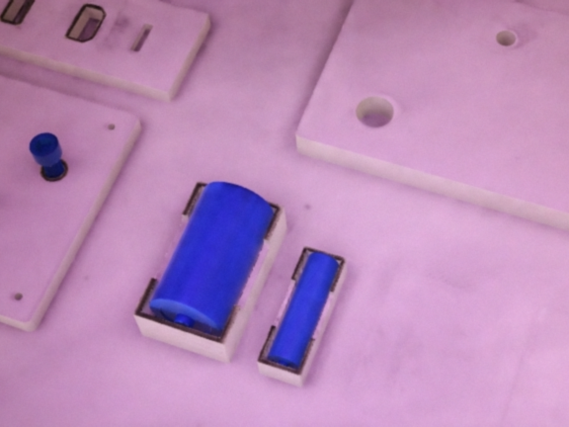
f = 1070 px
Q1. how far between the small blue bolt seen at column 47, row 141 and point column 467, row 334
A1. 19.7 cm

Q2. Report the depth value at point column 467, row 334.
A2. 43.9 cm

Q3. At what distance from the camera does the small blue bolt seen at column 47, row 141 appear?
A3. 46.9 cm

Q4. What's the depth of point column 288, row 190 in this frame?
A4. 47.9 cm

